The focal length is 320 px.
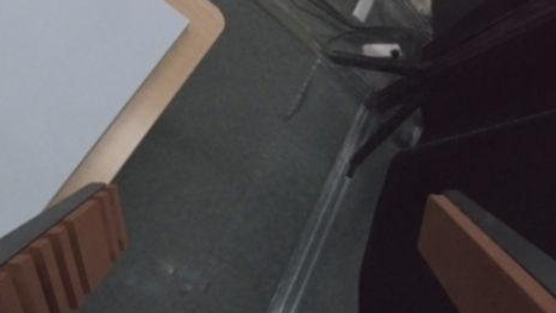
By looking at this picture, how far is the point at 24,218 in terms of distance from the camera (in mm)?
366

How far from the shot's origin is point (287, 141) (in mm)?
1227

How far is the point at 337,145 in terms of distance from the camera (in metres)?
1.327

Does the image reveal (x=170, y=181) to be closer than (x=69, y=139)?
No

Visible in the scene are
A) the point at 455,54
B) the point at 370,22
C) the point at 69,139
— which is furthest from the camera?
the point at 370,22

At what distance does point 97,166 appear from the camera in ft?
1.396

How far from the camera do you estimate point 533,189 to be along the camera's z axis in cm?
84.2

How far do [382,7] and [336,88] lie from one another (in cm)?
54.3

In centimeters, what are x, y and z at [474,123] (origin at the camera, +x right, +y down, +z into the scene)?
(78.3, -12.9, 129.7)

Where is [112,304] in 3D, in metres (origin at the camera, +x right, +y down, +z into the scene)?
(-0.462, 0.414, 0.879)

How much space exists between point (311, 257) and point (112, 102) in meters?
0.936

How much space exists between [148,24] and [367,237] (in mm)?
1130

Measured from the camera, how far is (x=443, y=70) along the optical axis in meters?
1.138

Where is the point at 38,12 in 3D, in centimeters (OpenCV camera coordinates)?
(-29.7, -17.8, 41.5)

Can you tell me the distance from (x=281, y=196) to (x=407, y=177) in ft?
1.700

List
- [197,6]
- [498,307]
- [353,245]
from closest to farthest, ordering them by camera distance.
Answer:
[498,307] < [197,6] < [353,245]

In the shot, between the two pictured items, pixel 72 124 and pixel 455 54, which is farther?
pixel 455 54

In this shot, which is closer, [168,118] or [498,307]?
[498,307]

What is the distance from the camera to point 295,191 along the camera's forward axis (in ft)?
3.946

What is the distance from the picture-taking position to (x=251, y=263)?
107.6cm

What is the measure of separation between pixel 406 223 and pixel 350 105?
21.22 inches

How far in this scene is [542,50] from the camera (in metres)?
1.133
